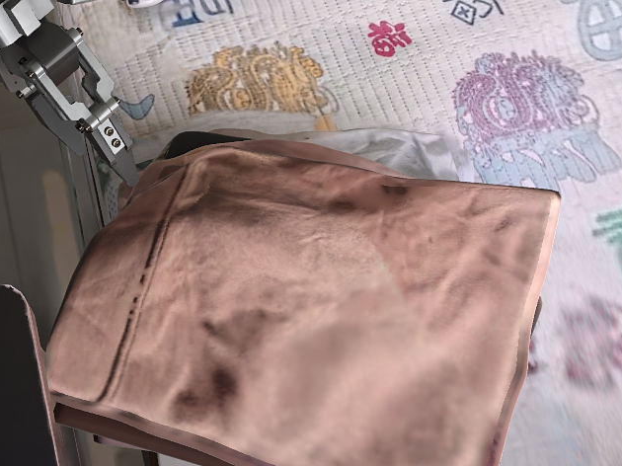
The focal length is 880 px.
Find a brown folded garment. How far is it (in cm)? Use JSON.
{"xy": [362, 384], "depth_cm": 64.1}
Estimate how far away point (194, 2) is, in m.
0.919
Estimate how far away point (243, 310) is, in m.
0.660
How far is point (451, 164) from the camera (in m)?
0.891
